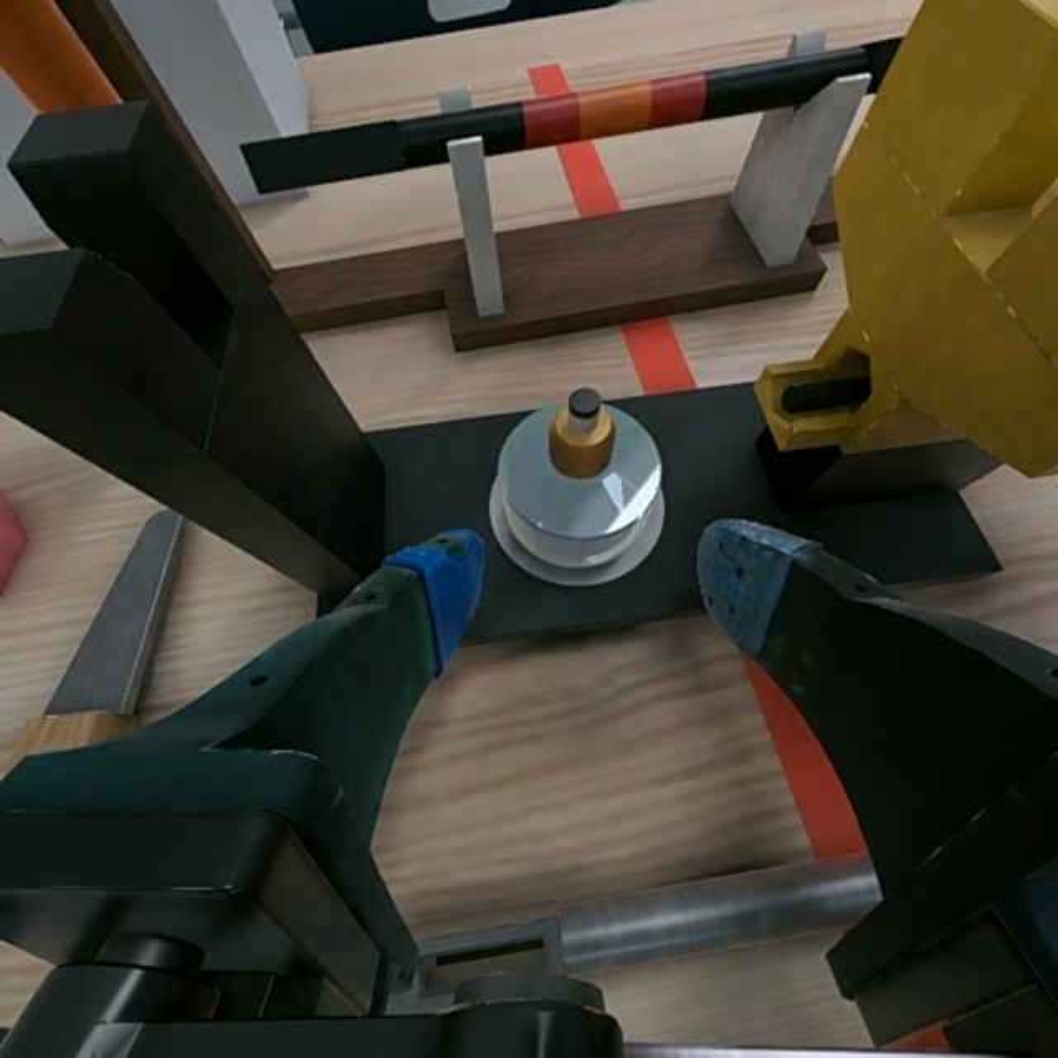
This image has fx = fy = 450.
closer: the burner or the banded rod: burner
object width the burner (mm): 46
